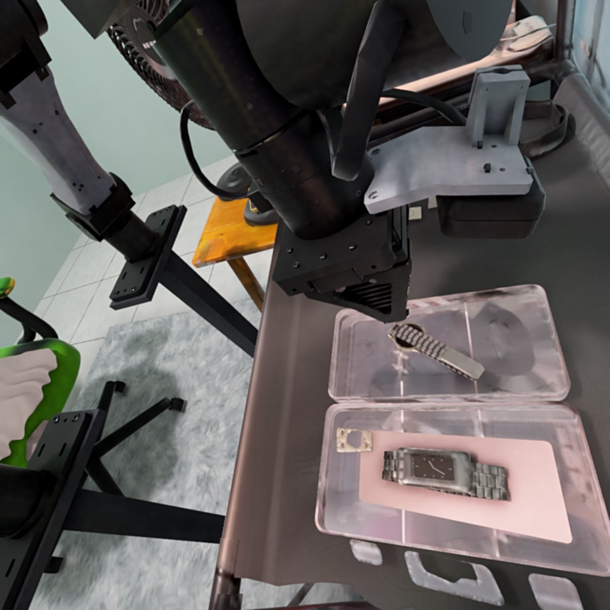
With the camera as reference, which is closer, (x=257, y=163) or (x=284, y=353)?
(x=257, y=163)

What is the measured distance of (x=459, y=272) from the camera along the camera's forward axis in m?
0.336

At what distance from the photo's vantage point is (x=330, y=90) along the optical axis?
0.370ft

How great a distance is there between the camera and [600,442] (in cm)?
22.4

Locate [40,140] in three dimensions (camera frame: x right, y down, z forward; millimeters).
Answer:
(-258, -160, 347)

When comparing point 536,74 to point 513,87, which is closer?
point 513,87

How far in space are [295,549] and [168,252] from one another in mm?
481

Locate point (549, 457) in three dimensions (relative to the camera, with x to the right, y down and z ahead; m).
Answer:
(0.157, 0.098, 0.229)

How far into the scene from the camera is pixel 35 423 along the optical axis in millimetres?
884

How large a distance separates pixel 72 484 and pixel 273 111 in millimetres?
448

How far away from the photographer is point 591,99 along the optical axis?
0.356m

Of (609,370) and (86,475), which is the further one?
(86,475)

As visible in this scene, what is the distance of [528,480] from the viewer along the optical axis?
0.228 metres

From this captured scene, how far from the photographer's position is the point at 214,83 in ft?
0.448

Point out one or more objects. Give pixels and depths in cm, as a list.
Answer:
- beige plate (361,449): 28.1 cm
- rectangular silver watch (463,479): 23.2 cm
- round wristwatch (408,332): 31.1 cm
- smartwatch (556,112): 36.4 cm

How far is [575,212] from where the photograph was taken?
1.043ft

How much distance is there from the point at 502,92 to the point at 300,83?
0.102m

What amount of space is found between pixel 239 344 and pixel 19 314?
28.50 inches
